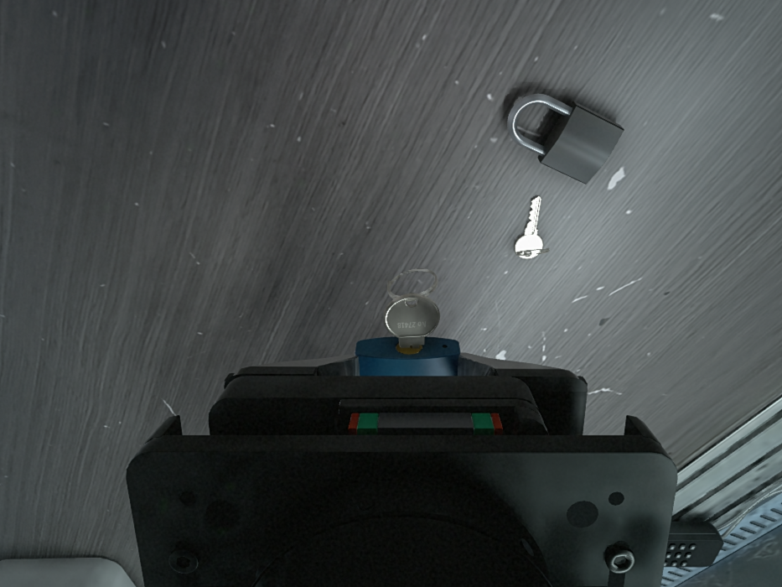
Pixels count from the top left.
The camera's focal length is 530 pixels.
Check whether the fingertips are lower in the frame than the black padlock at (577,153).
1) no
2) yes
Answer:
2)
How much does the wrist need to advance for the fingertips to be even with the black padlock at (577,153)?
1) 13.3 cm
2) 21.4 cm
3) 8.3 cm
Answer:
3)
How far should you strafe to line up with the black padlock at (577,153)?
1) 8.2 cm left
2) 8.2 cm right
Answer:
2)
